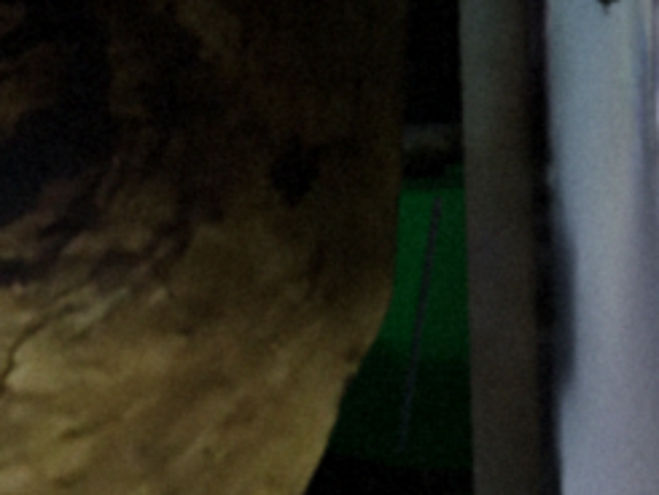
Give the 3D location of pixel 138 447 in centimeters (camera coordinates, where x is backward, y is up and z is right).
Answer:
(-38.6, -9.4, -8.8)

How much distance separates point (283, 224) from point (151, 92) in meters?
0.12

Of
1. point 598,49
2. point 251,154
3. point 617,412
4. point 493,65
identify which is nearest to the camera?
point 493,65

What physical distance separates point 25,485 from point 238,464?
136 mm

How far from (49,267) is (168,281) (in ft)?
0.22

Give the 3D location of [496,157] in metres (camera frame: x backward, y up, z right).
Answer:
(-0.109, 0.013, 0.025)

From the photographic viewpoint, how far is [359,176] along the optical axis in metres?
0.52

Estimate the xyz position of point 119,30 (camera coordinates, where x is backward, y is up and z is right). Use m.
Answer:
(-0.341, 0.096, -0.091)

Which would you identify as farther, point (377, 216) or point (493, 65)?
point (377, 216)

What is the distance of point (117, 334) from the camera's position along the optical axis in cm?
36.6

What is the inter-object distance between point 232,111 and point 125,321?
0.12m

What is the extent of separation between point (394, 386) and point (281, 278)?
120.9 cm

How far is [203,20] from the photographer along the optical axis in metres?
0.38

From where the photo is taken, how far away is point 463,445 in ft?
6.38

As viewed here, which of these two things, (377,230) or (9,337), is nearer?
(9,337)

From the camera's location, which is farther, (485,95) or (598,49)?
(598,49)

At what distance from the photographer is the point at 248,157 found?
0.42 meters

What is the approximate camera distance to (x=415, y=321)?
1.64m

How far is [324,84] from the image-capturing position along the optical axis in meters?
0.47

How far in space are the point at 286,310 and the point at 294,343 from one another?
24 millimetres

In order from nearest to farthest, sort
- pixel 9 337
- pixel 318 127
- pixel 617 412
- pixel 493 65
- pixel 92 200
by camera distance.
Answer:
pixel 493 65
pixel 617 412
pixel 9 337
pixel 92 200
pixel 318 127

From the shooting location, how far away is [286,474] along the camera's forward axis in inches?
19.38

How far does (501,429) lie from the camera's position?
116 millimetres
